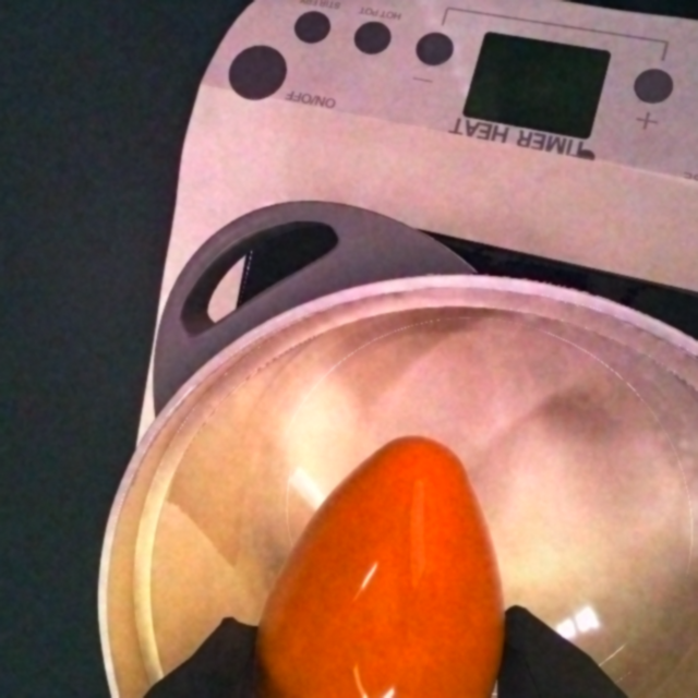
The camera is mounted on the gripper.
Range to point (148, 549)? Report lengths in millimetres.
~110 mm
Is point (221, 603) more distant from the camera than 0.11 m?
yes
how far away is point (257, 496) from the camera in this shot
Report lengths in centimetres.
~15.4 cm
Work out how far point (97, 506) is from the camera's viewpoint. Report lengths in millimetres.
~215 mm
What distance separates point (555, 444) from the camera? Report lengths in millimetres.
~138 mm
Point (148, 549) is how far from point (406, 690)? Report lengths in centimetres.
~5.3 cm
